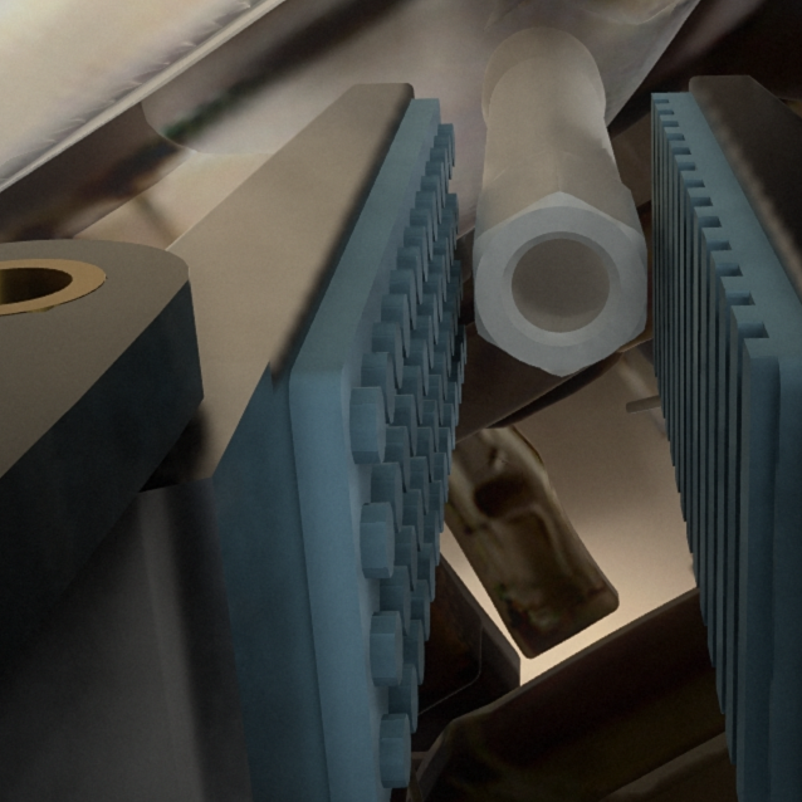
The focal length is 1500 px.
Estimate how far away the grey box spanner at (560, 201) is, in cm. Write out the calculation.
True size ≈ 1.1 cm
Opposite edges: (477, 201), (633, 201)
Size in the image = 633 - 477 = 156 px
Depth = focal length · true size / size in the image = 1500 · 1.1 / 156 = 10.6 cm
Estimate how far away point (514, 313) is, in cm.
10.1
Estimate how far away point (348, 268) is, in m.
0.070
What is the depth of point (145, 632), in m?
0.045
